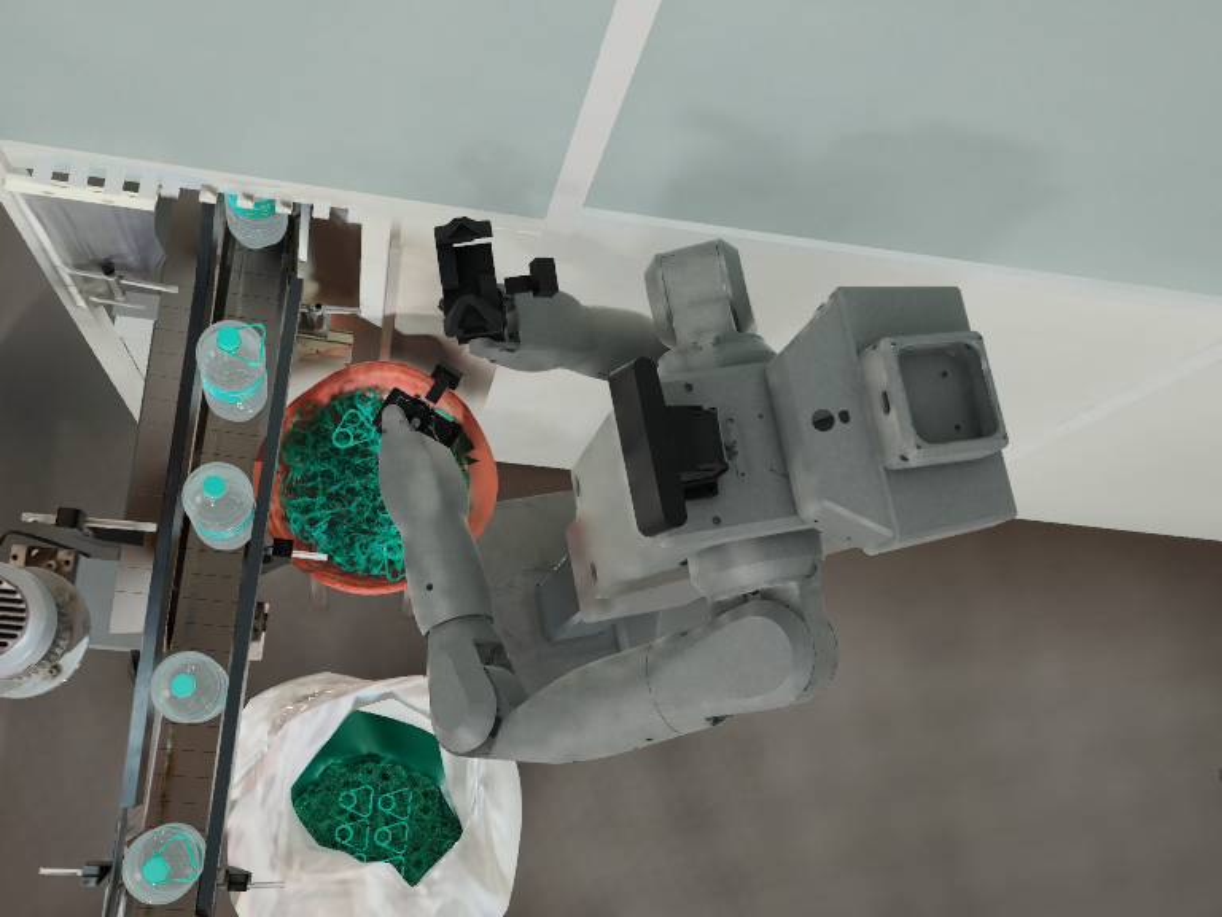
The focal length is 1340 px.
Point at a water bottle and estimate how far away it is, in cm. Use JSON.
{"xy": [236, 524], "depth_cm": 186.3}
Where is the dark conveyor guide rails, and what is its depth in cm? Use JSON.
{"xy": [159, 567], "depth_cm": 191.2}
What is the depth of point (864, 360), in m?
1.378
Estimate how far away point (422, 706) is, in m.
2.337
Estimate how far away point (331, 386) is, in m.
2.149
